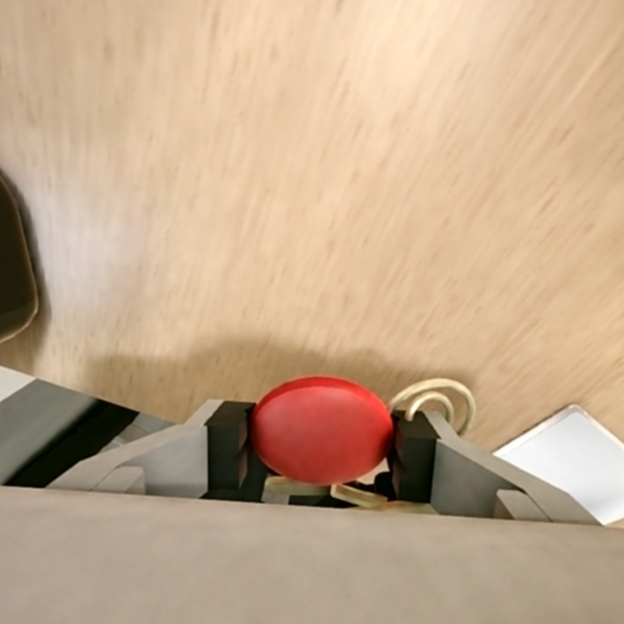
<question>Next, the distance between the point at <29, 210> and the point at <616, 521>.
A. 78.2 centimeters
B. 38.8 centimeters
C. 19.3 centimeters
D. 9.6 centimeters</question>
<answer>B</answer>
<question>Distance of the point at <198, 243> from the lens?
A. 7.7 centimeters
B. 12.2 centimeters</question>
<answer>B</answer>
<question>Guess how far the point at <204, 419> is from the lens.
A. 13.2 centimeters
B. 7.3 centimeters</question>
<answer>B</answer>
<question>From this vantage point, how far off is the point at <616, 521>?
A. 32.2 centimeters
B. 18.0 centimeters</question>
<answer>B</answer>
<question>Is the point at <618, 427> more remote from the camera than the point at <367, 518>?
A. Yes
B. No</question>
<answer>A</answer>
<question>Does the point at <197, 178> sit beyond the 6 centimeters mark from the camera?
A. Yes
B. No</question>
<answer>A</answer>
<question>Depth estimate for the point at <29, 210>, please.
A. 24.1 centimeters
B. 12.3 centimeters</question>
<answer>B</answer>
